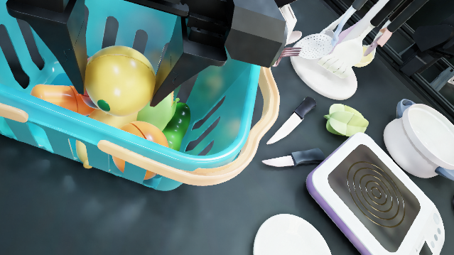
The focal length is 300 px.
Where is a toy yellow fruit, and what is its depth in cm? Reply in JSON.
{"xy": [115, 84], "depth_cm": 20.1}
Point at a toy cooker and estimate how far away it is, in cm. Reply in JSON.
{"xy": [366, 176], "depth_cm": 39.6}
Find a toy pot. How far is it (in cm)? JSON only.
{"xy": [425, 131], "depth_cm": 52.8}
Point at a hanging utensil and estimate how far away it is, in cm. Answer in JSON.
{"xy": [408, 11], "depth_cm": 41.0}
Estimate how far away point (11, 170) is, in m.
0.281
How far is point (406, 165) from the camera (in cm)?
46.9
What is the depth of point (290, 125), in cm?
43.6
